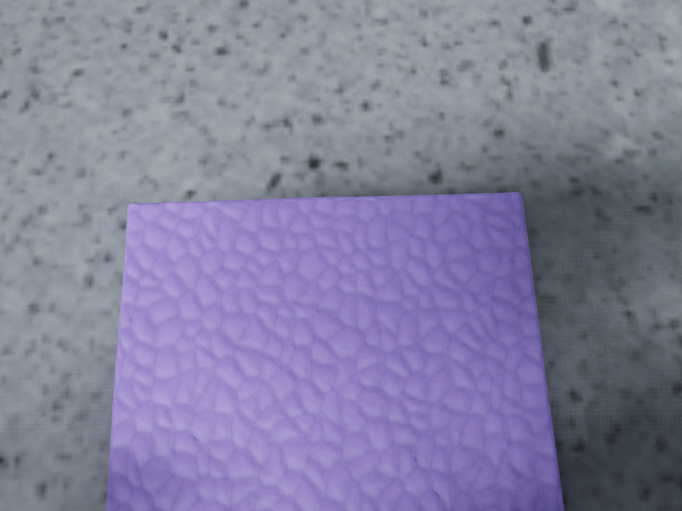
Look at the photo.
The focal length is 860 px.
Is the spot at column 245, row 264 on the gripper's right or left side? left
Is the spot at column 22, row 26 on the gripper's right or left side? left
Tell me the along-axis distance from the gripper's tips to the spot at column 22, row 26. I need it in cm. 11.4 centimetres
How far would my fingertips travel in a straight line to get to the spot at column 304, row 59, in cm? 11.3 centimetres
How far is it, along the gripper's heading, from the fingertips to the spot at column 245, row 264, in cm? 1.4 centimetres
